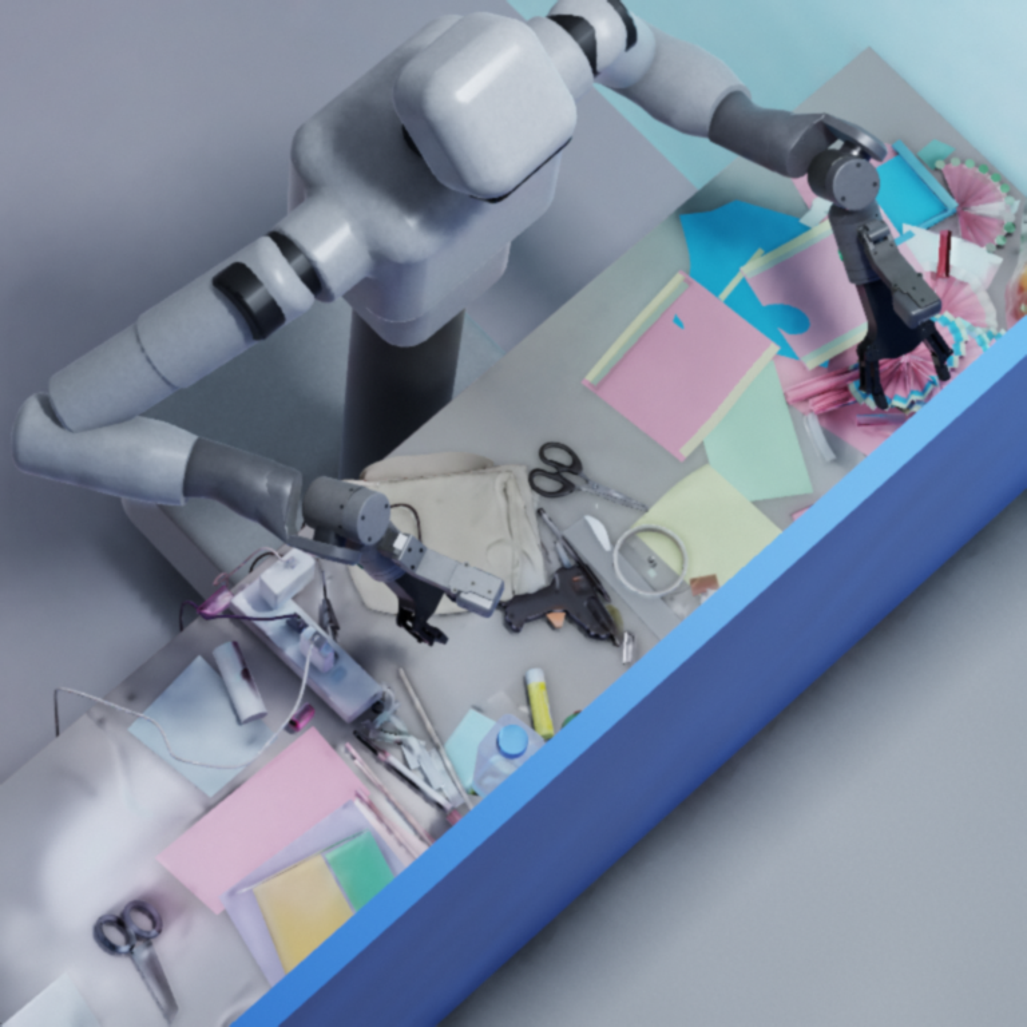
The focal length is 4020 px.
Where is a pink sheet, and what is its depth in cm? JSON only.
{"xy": [692, 393], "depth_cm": 472.6}
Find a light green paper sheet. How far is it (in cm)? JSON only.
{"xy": [762, 459], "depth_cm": 470.5}
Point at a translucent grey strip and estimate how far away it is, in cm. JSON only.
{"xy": [649, 615], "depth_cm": 462.8}
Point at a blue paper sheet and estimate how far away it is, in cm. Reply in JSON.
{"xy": [718, 242], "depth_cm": 479.6}
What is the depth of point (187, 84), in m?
5.62
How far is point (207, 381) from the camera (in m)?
5.19
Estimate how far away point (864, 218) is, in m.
4.41
